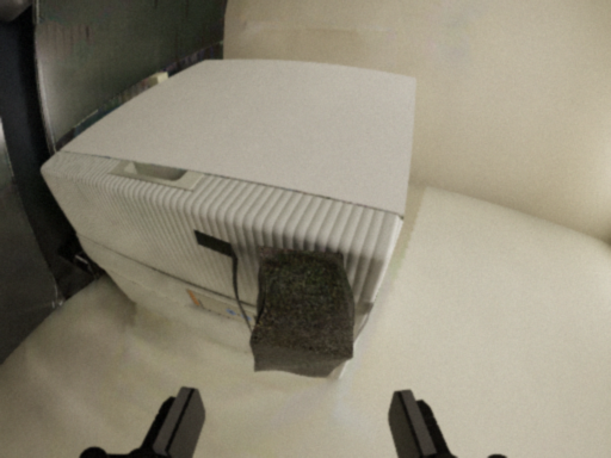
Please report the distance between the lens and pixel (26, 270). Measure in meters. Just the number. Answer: 0.30
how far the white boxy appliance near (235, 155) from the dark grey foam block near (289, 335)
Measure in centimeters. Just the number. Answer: 17
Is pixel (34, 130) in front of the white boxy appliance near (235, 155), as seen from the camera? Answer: no
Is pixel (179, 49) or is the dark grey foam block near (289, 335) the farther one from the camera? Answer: pixel (179, 49)
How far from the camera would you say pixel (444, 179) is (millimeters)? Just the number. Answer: 1046
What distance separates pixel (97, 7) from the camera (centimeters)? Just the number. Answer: 28
